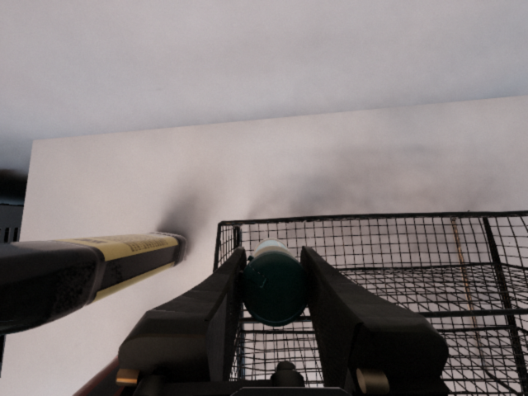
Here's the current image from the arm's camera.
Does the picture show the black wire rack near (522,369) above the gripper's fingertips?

No.

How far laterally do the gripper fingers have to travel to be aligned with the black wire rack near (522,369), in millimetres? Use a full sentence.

Compared with the fingertips, the black wire rack near (522,369) sits off to the side by 306 mm right.

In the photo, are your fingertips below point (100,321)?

No.

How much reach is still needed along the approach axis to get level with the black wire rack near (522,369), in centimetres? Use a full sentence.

Counting only the direction the gripper points, the black wire rack near (522,369) is ahead of the jaw tips by 4.9 cm.

